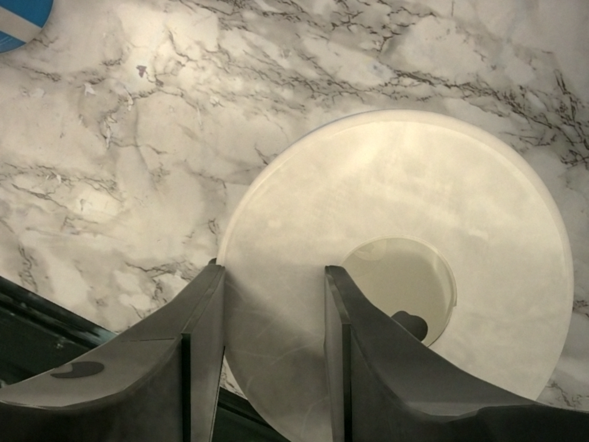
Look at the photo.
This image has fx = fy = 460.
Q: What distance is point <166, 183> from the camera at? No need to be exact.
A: 15 inches
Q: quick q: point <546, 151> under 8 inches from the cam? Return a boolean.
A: False
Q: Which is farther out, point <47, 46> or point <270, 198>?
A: Point <47, 46>
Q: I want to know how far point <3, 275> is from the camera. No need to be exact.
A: 15 inches
